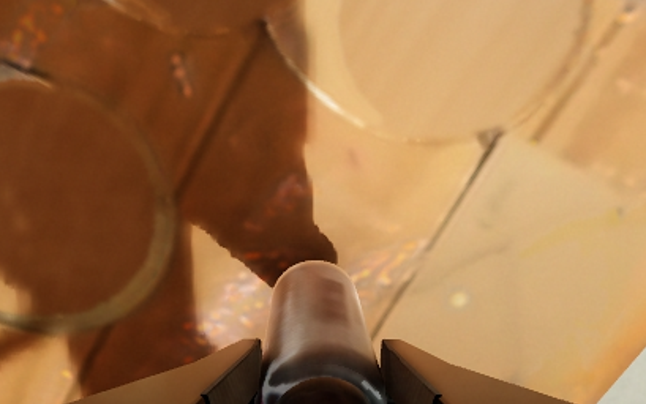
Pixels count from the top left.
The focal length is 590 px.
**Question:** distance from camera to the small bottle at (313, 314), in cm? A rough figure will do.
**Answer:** The small bottle at (313, 314) sits about 14 cm away.

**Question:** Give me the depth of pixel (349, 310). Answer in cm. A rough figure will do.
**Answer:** That's 15 cm.

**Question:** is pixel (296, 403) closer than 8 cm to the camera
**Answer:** No.

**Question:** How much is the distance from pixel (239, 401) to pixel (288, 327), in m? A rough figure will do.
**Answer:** Best guess: 0.04 m.

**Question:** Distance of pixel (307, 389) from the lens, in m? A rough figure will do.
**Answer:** I'd say 0.12 m.

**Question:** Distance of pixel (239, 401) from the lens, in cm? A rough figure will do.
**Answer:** The camera is 11 cm from pixel (239, 401).

